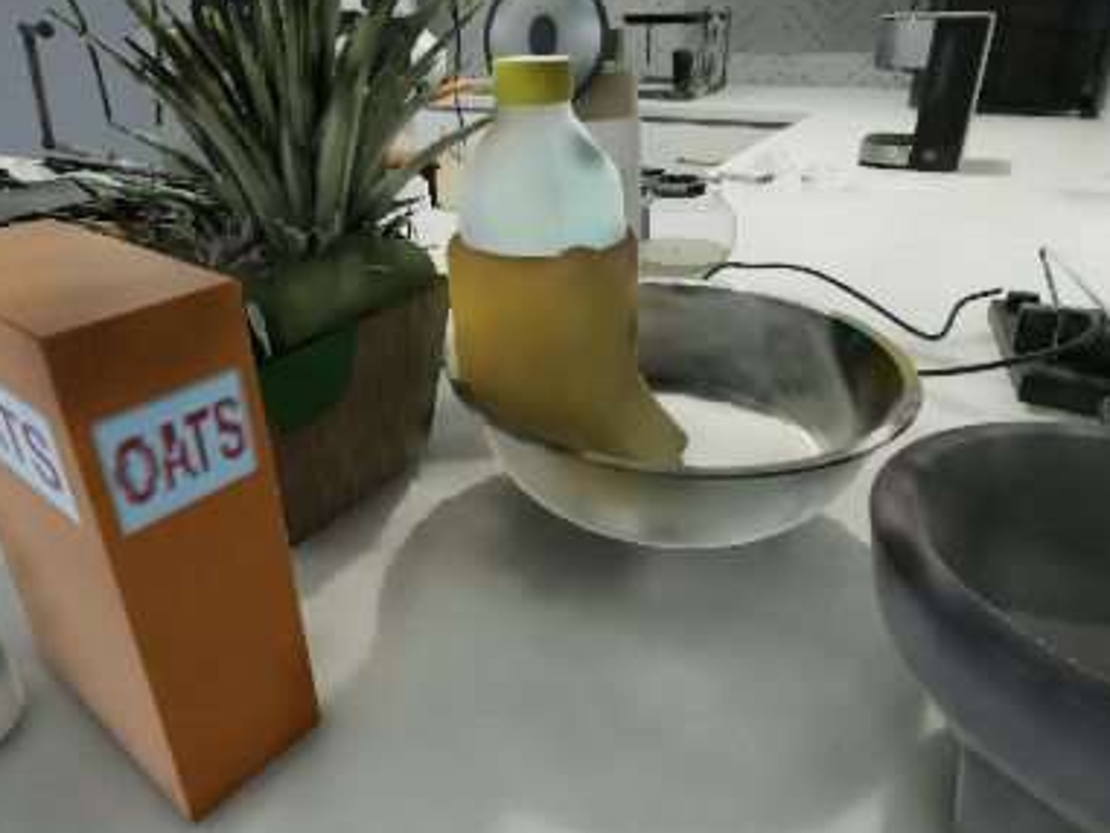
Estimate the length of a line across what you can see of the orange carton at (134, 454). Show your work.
Real size ≈ 24.8 cm
Opposite edges: (40, 218), (260, 771)
Size in the image = √((260 - 40)² + (771 - 218)²) = 595 px
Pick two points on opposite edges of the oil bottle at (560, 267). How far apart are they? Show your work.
Real size ≈ 10.0 cm
Opposite edges: (449, 295), (637, 249)
Size in the image = √((637 - 449)² + (295 - 249)²) = 194 px
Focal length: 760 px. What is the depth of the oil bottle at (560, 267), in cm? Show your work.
Distance = focal length · real size / size in the image = 760 · 10.0 / 194 = 39.2 cm
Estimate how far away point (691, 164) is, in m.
2.33
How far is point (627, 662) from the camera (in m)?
0.38
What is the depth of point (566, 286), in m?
0.36
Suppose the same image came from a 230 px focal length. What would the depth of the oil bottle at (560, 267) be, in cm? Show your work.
Distance = focal length · real size / size in the image = 230 · 10.0 / 194 = 11.9 cm
